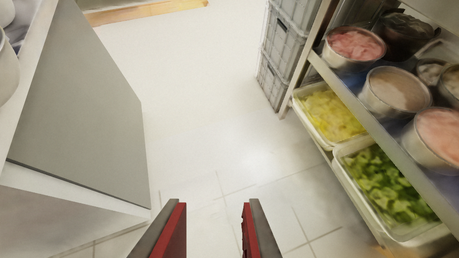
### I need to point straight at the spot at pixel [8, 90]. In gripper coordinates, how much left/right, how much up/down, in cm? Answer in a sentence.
The gripper should go 27.7 cm to the left and 6.2 cm up.

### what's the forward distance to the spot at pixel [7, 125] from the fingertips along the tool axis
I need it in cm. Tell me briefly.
Roughly 21.0 cm.

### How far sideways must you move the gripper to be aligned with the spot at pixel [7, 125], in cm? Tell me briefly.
Roughly 31.9 cm to the left.

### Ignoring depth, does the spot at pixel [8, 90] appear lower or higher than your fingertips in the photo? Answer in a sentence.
In the photo, the spot at pixel [8, 90] appears higher than the fingertips.

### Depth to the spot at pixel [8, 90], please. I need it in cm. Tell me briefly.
Roughly 24.4 cm.

